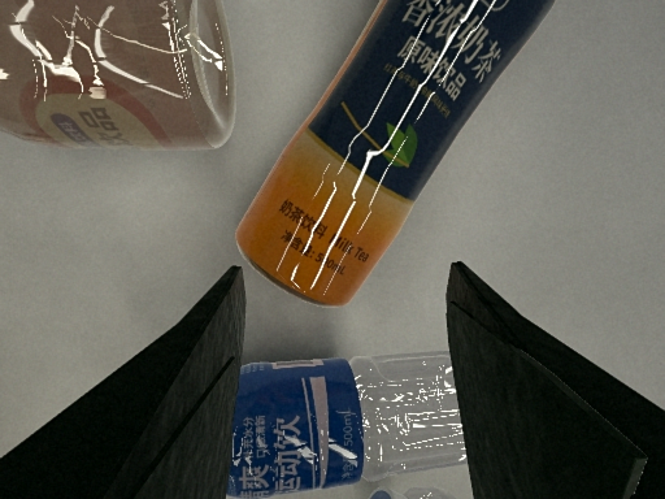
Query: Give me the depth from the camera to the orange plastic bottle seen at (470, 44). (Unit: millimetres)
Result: roughly 125 mm
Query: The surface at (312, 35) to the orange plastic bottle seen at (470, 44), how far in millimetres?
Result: roughly 80 mm
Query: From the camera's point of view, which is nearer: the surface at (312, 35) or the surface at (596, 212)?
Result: the surface at (312, 35)
